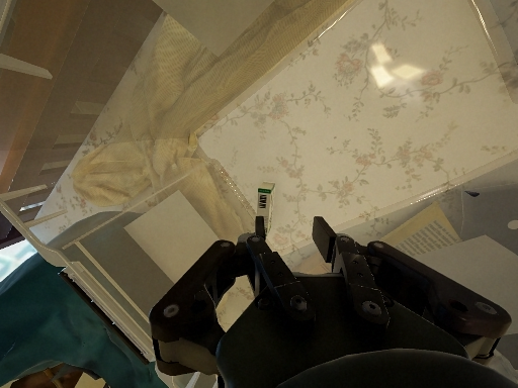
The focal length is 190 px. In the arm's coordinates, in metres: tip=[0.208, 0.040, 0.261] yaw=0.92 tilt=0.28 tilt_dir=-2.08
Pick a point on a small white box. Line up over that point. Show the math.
Small white box: at (269, 191)
Spot straight below the gripper: (300, 175)
Offset right in the picture ~ -0.049 m
Offset up in the picture ~ -0.022 m
Picture right, in the arm's axes = (cos(yaw), sin(yaw)) = (cos(0.92), sin(0.92)) = (0.606, 0.796)
Picture up, in the arm's axes = (-sin(yaw), cos(yaw)) = (-0.796, 0.606)
Move = offset right * picture right + offset up * picture up = -0.049 * (0.606, 0.796) + (-0.022) * (-0.796, 0.606) = (-0.012, -0.052) m
Target = tip + move = (0.208, 0.040) + (-0.012, -0.052) = (0.196, -0.012) m
Length of the move = sqrt((-0.012)**2 + (-0.052)**2) = 0.053 m
Lined up before the move (within 0.02 m)? 0.053 >= 0.02, so no
